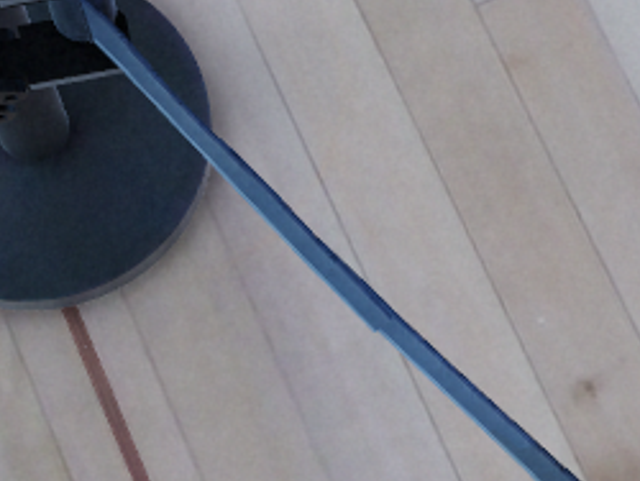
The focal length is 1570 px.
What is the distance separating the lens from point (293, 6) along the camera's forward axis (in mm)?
1482

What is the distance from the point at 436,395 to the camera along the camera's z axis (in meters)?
1.394

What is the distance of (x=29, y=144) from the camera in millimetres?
1339

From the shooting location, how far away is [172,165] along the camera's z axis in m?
1.393

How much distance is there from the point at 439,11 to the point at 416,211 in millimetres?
198

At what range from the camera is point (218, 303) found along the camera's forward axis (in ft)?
4.623

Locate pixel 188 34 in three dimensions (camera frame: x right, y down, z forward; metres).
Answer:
(-0.122, -0.192, 1.472)

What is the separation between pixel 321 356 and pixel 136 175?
228mm

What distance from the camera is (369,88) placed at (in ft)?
4.802

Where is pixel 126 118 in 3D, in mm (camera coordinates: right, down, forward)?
(-170, -107, 1402)

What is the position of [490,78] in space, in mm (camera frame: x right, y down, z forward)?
(160, -153, 1469)

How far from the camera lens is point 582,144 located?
1.456 metres

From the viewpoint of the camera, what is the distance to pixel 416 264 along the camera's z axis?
142.3cm

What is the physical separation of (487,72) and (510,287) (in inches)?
8.16

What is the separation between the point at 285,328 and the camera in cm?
140.5

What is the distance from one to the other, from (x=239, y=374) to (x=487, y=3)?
0.424 metres

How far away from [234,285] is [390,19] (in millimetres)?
295
